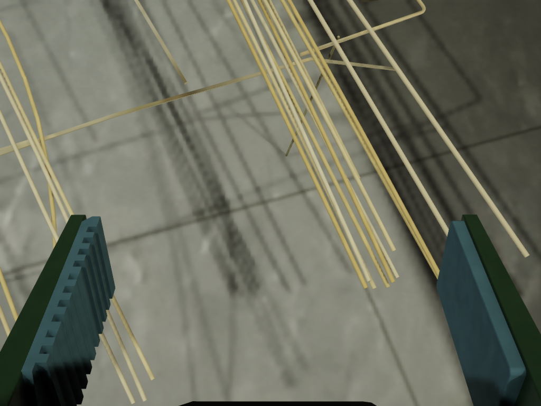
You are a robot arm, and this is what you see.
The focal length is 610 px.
**Question:** Distance between the surface at (63,356) and the thin pale wooden stick at (314,7) please
No need to be exact.
**Answer:** 37 centimeters.

**Question:** Which of these is closer to the viewer: the thin pale wooden stick at (314,7) or the surface at (498,389)?
**Answer:** The surface at (498,389).

**Question:** Tell me the distance between the camera and the surface at (47,390). No need to be exact.
**Answer:** 12 centimeters.

**Question:** Length of the straight line joining the surface at (356,249) and the surface at (337,137)? No need to be exact.
**Answer:** 8 centimeters.

**Question:** how far away is the surface at (512,287) from the camera in this shot
No need to be exact.
**Answer:** 13 centimeters.

**Question:** Can you measure the surface at (498,389) to the surface at (512,287)? No need to be exact.
**Answer:** 2 centimeters.

**Question:** The surface at (337,137) further away than the surface at (63,356)?
**Answer:** Yes.

**Question:** How far is the surface at (312,42) from the surface at (47,390)? No need to be exact.
**Answer:** 35 centimeters.

